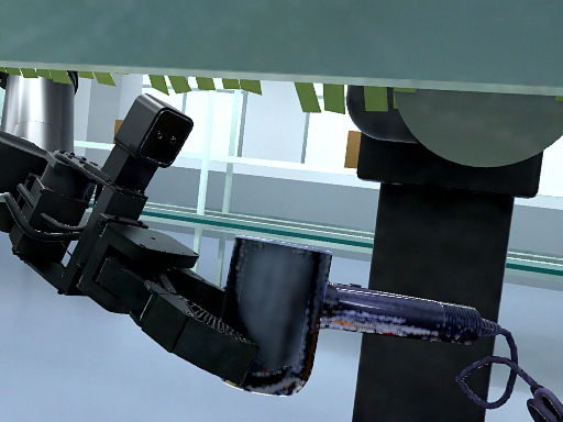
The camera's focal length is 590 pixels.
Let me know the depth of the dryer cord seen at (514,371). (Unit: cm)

54.3

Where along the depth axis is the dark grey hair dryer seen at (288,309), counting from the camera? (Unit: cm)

37.8

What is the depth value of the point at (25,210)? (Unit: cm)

50.9

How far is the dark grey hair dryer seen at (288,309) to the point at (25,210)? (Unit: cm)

26.8

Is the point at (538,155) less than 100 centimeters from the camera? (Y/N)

Y.

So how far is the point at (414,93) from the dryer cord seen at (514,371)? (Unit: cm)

38.0

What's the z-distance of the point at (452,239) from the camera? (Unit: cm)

65.9

